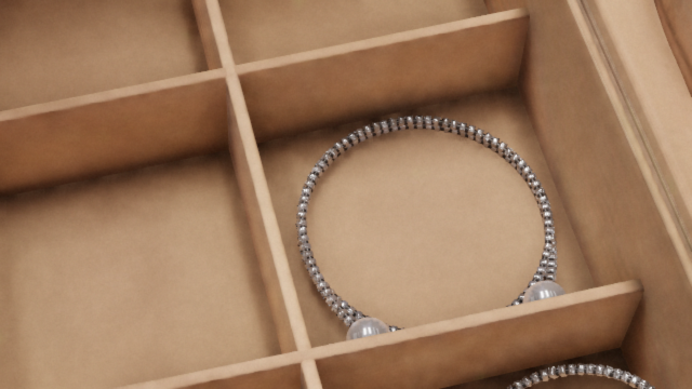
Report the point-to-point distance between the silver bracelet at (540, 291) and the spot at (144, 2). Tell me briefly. About 5.6 inches.
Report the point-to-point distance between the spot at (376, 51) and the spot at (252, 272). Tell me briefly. About 2.5 inches.
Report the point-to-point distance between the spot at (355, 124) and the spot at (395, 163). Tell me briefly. About 0.6 inches.
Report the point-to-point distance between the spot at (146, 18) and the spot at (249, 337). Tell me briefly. About 4.1 inches.
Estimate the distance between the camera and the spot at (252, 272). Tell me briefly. 15.8 inches or so.
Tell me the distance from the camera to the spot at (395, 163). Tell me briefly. 16.6 inches or so.
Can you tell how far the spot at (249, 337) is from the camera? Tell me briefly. I'd say 15.4 inches.
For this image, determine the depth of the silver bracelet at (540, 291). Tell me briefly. Maybe 15.3 inches.
